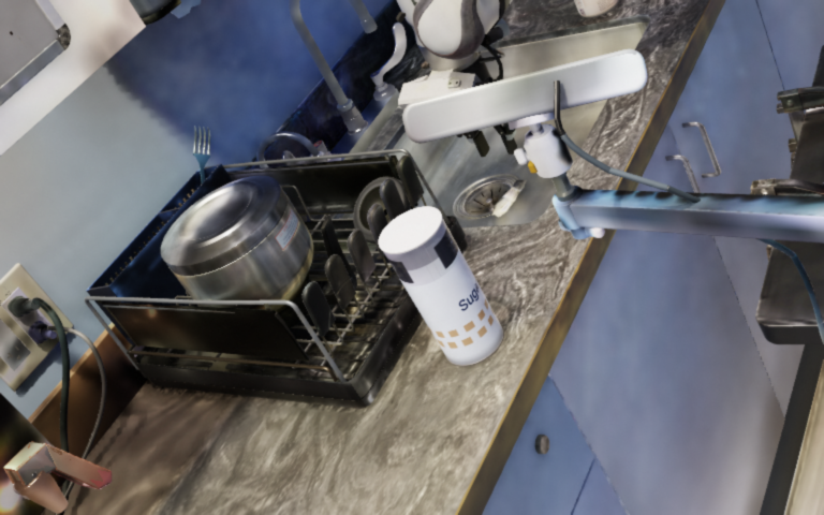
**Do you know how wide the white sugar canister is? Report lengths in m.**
0.07

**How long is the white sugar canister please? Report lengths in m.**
0.19

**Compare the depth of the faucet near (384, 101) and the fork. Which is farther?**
faucet

